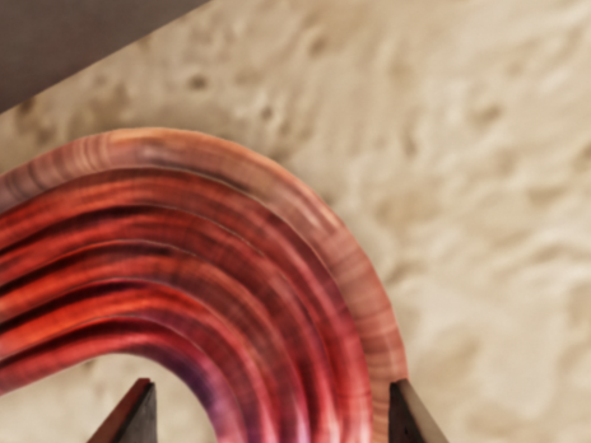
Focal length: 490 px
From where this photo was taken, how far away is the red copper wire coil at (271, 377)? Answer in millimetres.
I'd estimate 172 mm.
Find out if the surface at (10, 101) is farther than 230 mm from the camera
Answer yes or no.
no
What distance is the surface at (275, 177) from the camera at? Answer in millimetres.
It's roughly 170 mm from the lens.
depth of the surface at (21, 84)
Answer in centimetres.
Its depth is about 13.6 cm.
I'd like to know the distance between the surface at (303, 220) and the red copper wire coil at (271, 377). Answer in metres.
I'd say 0.056 m.
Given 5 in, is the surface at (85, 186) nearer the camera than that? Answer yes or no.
no
